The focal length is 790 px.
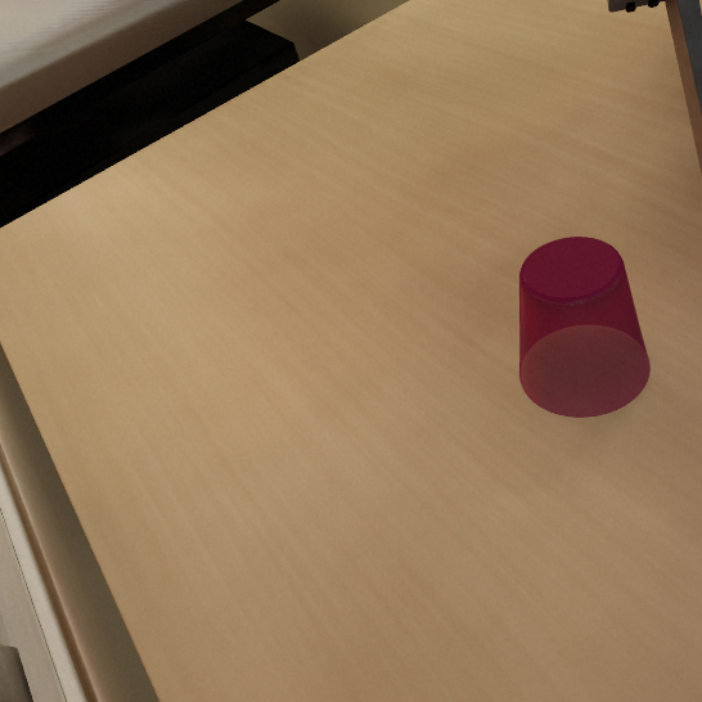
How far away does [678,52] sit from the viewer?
10.74 inches

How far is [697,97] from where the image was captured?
25.4cm

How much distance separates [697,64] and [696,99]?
0.011 m

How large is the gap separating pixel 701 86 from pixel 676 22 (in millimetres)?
30

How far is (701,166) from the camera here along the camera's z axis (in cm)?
26.6

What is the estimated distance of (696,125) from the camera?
0.263 m

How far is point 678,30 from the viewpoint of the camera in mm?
266

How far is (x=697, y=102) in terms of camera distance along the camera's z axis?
0.836ft

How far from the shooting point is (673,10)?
0.885 ft

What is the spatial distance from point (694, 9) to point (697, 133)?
40 millimetres

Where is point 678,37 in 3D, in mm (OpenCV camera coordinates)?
(112, -107, 269)

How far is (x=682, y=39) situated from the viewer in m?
0.263

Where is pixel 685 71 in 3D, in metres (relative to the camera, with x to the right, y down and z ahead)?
(0.113, -0.095, 0.265)
